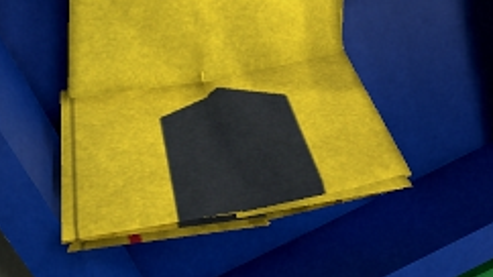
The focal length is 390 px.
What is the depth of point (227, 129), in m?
0.19
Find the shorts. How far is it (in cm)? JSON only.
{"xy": [174, 9], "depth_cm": 19.9}
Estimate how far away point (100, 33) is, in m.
0.20
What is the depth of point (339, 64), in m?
0.21
